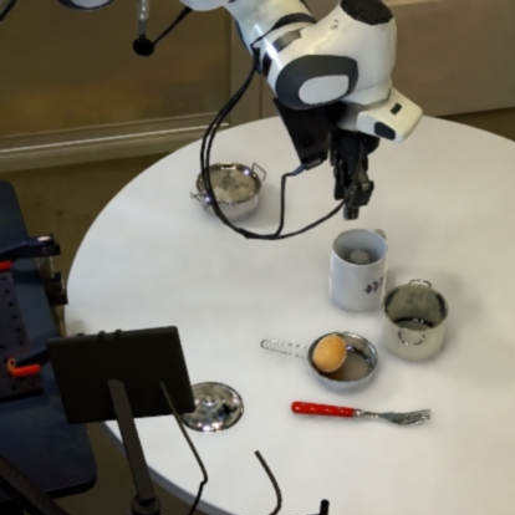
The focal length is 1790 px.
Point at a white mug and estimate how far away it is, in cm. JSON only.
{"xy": [363, 294], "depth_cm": 262.0}
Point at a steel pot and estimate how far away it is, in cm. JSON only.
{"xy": [404, 338], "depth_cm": 255.3}
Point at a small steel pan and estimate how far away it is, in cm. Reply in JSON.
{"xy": [347, 375], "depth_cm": 255.6}
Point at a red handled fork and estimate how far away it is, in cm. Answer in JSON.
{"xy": [332, 412], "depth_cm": 248.9}
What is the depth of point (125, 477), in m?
3.340
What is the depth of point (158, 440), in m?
2.443
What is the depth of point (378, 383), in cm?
254.9
